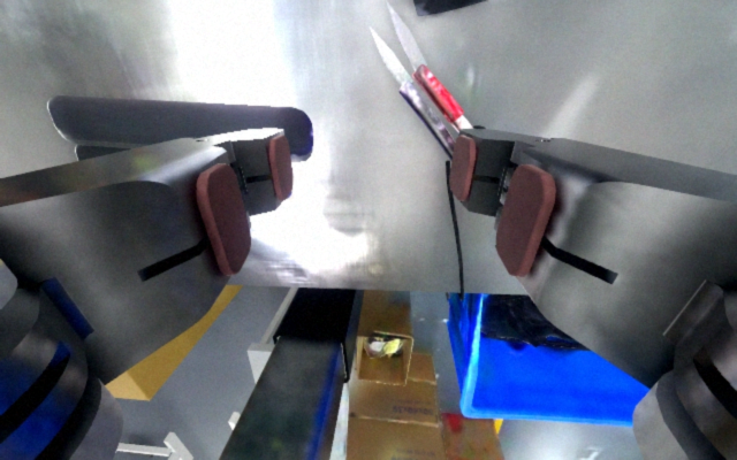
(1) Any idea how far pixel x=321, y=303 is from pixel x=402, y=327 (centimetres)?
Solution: 73.3
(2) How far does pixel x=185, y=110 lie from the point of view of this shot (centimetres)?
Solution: 19.4
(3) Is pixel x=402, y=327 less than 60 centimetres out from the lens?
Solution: No.
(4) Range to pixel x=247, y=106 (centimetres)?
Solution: 18.8
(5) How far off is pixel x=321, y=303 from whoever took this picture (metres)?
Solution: 0.540
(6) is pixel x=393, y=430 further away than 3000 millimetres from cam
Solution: No.
